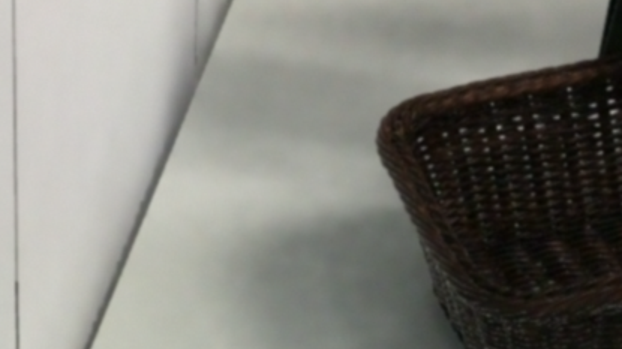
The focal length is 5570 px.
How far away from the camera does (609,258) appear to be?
117.27 inches

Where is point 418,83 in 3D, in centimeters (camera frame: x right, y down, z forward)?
(6.0, -5.1, 311.8)

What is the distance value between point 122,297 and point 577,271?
0.796 ft

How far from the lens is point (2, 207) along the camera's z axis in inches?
105.65

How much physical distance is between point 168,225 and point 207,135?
0.272 ft

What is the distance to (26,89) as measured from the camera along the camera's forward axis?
269.2cm

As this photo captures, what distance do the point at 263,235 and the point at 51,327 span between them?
200 mm

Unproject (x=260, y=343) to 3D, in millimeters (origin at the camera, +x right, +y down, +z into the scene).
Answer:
(-27, 89, 2933)

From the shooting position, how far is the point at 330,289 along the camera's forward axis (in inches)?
116.93

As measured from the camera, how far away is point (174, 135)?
311.1 cm

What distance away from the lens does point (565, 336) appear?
283.0cm

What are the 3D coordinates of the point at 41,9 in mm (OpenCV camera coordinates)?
(-130, -80, 2699)

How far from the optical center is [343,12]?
316.9 centimetres

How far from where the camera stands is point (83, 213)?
2880 mm

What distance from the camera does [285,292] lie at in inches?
116.82
